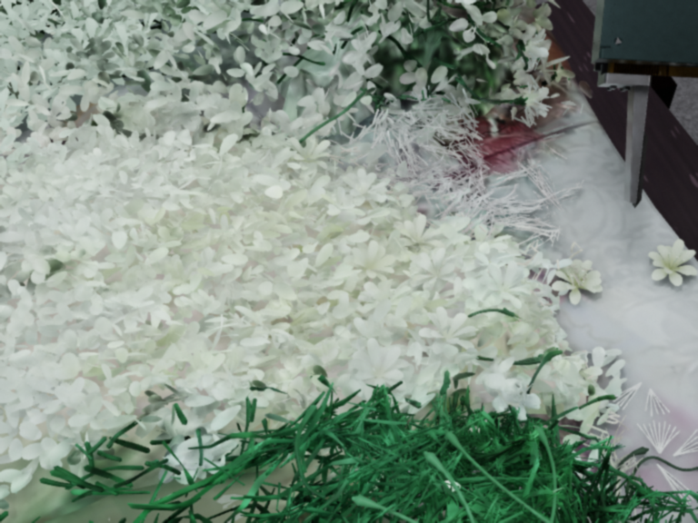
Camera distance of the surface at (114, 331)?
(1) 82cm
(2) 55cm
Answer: 2
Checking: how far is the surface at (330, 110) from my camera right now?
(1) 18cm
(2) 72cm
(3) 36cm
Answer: 2
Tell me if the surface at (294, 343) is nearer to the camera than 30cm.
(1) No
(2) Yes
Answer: 1
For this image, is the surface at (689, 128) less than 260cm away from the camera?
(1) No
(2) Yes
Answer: 2
